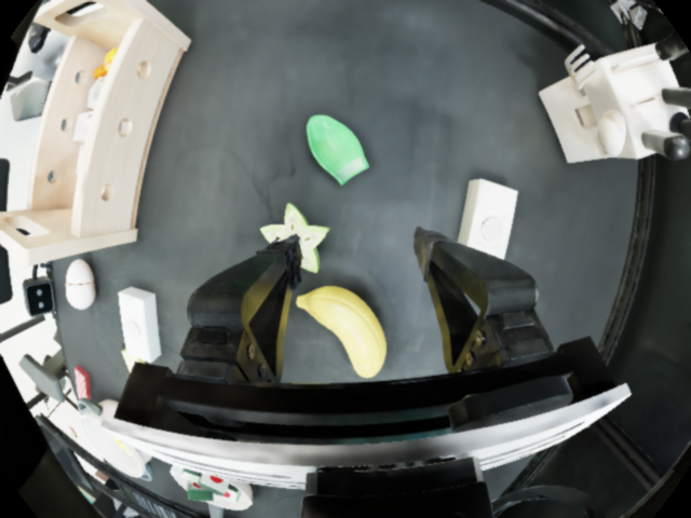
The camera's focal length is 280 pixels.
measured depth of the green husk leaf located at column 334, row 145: 198 mm.
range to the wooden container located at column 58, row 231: 133 mm.
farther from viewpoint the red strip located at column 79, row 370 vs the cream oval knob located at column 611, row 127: The red strip.
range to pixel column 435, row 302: 122 mm.
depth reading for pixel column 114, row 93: 128 mm.
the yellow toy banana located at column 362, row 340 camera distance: 196 mm.
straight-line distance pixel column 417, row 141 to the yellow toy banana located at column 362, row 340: 157 mm.
